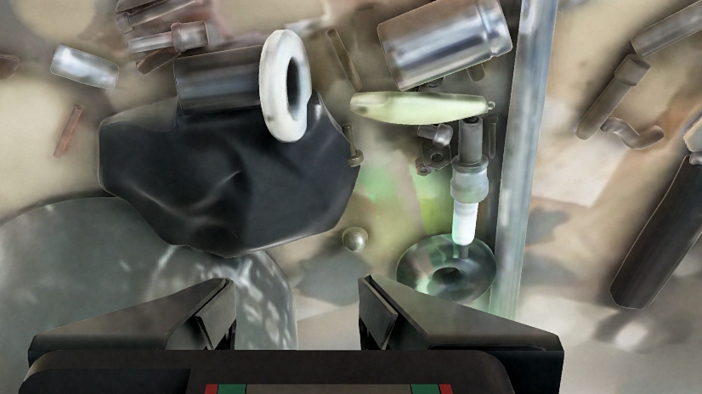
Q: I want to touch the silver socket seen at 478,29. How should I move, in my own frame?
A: right: 5.9 centimetres, then up: 4.7 centimetres, then forward: 10.5 centimetres
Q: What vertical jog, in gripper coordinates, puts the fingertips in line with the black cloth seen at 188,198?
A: down: 1.3 centimetres
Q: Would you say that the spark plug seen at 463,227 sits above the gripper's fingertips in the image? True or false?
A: true
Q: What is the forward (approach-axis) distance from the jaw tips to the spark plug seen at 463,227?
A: ~15.0 centimetres
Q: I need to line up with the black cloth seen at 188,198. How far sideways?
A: left: 4.1 centimetres
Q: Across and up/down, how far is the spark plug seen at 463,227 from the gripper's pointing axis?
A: right: 6.8 centimetres, then down: 4.4 centimetres
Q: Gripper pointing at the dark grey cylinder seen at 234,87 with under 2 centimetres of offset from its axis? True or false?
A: false
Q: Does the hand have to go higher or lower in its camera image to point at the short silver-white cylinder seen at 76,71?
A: up
